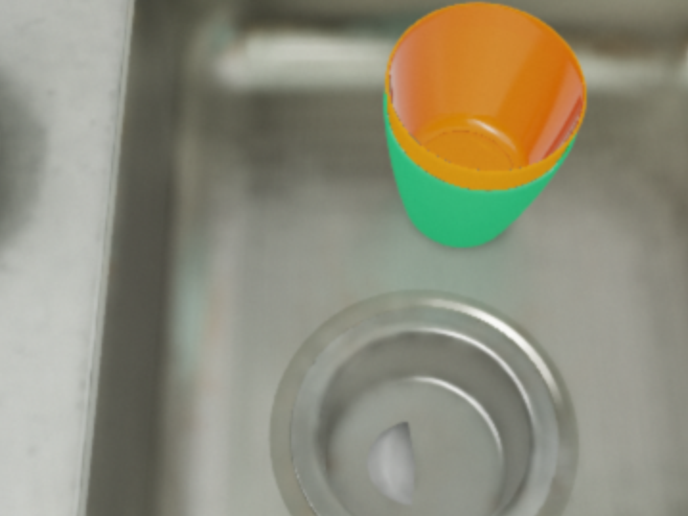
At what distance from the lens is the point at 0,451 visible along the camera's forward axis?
0.32 m

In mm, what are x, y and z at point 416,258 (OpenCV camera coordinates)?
(32, 0, 518)

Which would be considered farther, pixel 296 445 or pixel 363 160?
pixel 363 160

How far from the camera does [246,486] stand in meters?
0.47

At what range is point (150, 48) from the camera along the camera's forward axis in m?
0.45

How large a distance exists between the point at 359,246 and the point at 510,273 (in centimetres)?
6.8

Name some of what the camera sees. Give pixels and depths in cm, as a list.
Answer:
- orange cup (493,60): 48.6 cm
- green cup (443,200): 45.9 cm

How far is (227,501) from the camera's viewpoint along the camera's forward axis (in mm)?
468

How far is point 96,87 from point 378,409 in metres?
0.22

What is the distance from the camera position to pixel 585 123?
549mm

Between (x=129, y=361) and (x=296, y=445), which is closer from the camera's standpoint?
(x=129, y=361)

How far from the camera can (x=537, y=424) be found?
0.49 metres

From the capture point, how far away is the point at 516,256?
0.52 m

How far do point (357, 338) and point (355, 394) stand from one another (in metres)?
0.04

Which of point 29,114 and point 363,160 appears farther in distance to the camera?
point 363,160

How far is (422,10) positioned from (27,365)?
0.29 metres

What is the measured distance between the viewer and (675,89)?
1.835 ft

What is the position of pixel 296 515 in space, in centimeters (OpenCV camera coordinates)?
(-1.8, 9.9, 46.8)
